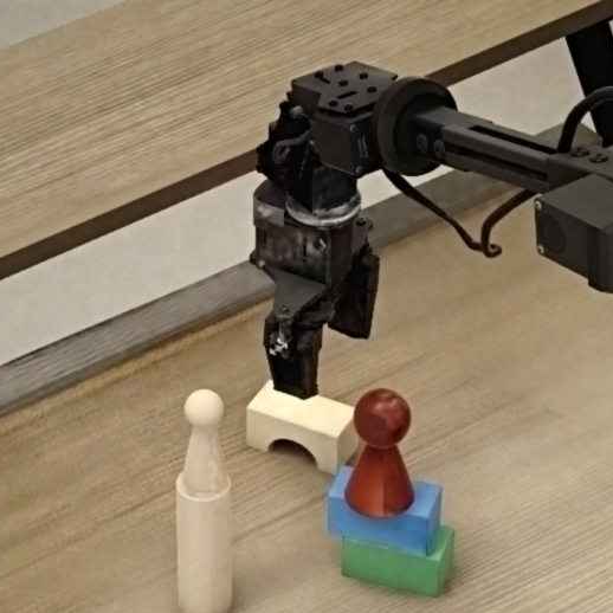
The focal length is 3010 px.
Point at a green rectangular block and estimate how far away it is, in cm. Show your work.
Location: (401, 562)
Opposite edges: (342, 557), (453, 561)
Apparent size = sqrt((453 - 342)^2 + (561 - 557)^2) = 111 px
Actual size ≈ 6.3 cm
Depth = focal length * actual size / apparent size = 3010 * 6.3 / 111 = 170.8 cm
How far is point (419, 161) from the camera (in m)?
1.495
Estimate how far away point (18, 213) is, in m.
1.738
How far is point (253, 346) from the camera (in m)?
1.858
